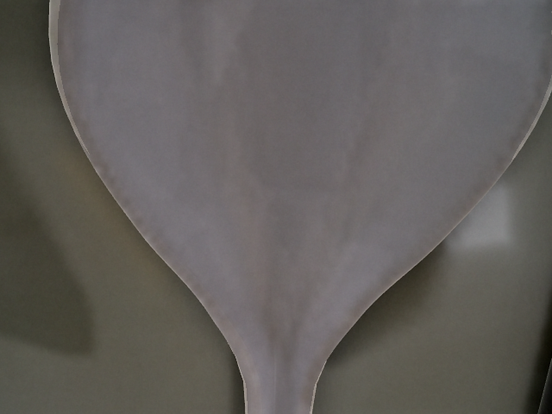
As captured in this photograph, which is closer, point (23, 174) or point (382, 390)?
point (23, 174)

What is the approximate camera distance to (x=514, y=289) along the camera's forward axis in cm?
9.3

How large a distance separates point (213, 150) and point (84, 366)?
5.1 centimetres

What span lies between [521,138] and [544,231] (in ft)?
0.122

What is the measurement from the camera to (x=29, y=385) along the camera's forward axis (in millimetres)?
105

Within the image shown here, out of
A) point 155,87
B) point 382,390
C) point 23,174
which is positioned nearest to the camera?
point 155,87

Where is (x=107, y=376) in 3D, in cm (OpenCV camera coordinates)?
(-2.7, 2.7, 10.4)

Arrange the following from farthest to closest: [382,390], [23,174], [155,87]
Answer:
[382,390] → [23,174] → [155,87]

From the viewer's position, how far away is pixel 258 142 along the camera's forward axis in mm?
72

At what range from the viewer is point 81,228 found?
8.8cm

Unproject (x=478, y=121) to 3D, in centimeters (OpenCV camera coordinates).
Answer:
(1.8, -0.8, 5.8)

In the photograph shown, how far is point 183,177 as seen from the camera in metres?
0.070

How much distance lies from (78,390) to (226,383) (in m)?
0.024

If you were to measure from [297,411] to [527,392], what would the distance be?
0.124 feet

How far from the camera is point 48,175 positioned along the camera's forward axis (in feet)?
0.274

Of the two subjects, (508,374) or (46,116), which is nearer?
(46,116)

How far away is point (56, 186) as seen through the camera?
0.277 ft

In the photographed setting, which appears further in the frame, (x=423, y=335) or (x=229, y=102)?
(x=423, y=335)

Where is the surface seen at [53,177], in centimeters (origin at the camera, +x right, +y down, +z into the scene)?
(-2.9, -0.4, 8.4)

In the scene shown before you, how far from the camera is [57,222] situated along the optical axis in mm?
88

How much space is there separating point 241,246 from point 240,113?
0.068ft

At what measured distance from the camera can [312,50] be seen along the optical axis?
2.45 inches
